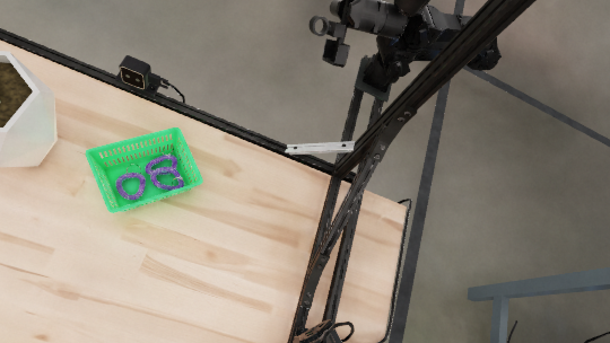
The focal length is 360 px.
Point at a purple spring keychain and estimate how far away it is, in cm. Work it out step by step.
Location: (141, 177)
Edges: (126, 198), (134, 172)
Size in the image = √((134 − 126)² + (198 − 172)²) = 27 px
Actual size ≈ 4.9 cm
Depth = focal length × actual size / size in the image = 360 × 4.9 / 27 = 65.3 cm
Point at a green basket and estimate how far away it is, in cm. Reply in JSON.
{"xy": [106, 172], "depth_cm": 64.7}
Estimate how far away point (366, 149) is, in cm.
65.8
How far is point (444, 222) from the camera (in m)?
1.932
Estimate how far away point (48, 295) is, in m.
0.568
